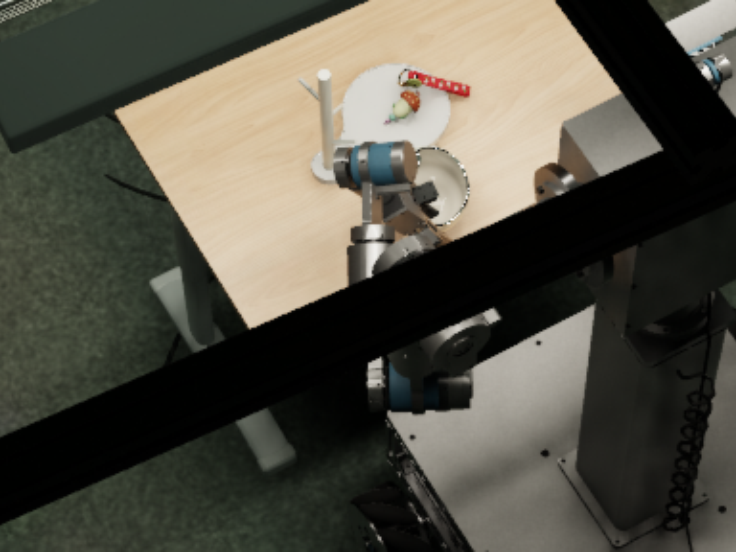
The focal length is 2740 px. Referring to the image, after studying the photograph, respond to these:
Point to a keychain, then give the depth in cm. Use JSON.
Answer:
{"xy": [445, 85], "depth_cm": 425.0}

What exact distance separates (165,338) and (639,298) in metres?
1.48

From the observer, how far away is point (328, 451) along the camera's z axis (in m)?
4.68

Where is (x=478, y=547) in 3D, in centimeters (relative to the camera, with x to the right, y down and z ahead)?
(17.0, 41.9, 423.7)

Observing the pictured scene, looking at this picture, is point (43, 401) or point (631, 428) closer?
point (631, 428)

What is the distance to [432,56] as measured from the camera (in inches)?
169.80

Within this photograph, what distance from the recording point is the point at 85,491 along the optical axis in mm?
4644

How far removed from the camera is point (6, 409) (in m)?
4.72

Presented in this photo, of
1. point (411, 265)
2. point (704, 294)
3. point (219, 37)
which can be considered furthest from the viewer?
point (704, 294)

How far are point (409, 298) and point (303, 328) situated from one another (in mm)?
87

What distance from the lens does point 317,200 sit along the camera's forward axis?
418.5 centimetres

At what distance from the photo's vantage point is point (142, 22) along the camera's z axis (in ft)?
8.72

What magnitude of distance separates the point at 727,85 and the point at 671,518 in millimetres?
995

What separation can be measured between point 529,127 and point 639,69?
79.47 inches

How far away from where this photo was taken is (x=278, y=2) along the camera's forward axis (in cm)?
266.6

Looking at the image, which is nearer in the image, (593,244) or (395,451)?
(593,244)

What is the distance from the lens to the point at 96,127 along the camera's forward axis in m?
5.01

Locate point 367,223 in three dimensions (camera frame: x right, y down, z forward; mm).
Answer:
(-1, -72, 3717)
